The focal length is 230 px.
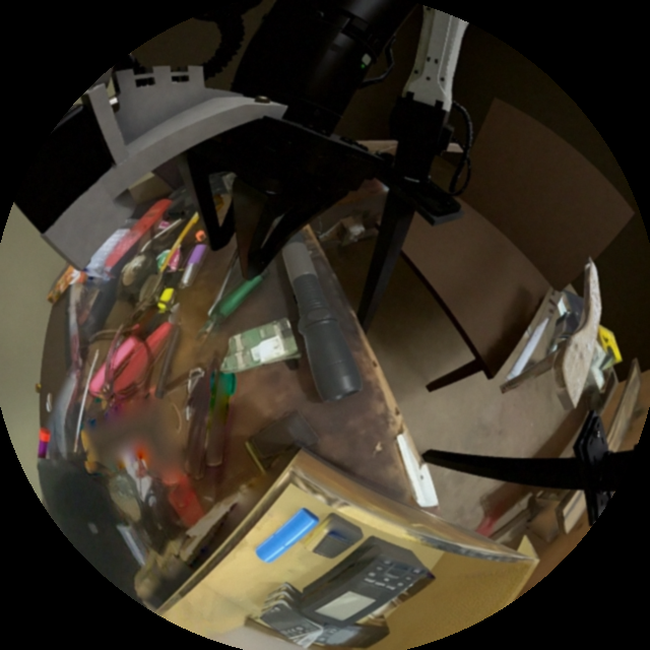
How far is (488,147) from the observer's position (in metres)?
0.569

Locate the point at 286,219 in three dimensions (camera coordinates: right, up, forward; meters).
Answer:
(-0.023, 0.062, 0.126)

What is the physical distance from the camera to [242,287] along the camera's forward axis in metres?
0.229

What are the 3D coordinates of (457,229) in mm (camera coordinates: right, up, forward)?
(501, 363, 721)

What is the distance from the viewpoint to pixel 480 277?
2.049 ft

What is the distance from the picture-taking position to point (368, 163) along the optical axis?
3.23 inches

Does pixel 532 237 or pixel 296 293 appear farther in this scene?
pixel 532 237

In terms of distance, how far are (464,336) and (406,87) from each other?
0.580 metres

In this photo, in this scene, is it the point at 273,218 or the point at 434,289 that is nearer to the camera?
the point at 273,218

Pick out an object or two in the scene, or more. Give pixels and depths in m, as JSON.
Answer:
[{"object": "red tapered tube", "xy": [131, 372], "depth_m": 0.187}, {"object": "green circuit board", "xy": [257, 339], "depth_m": 0.210}, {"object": "dark grey handheld gadget", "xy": [397, 571], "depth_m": 0.097}, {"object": "green screwdriver", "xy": [229, 299], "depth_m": 0.223}]

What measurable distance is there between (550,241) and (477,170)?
42.5cm

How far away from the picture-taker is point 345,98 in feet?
0.210

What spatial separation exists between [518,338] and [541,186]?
0.612m

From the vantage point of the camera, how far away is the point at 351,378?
172mm

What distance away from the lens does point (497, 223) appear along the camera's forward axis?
0.739 metres

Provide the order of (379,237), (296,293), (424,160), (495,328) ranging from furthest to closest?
(495,328) → (379,237) → (424,160) → (296,293)

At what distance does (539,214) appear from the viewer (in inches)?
21.56

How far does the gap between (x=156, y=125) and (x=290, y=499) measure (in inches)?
9.40
